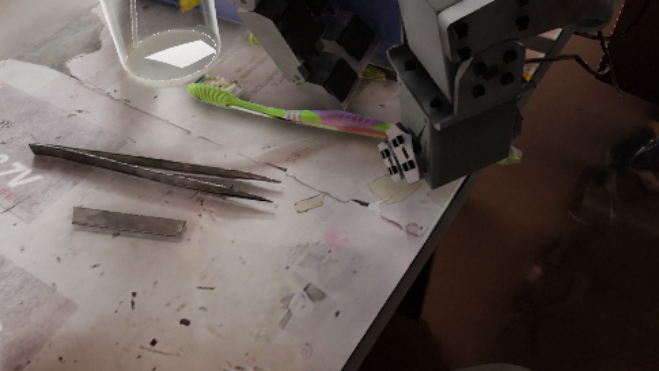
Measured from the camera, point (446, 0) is 15.2 cm away.
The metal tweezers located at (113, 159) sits 31.4 cm from the camera.
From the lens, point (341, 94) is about 32.9 cm away.
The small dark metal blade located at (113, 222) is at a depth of 28.7 cm.
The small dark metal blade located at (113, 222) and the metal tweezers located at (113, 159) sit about 4.4 cm from each other.
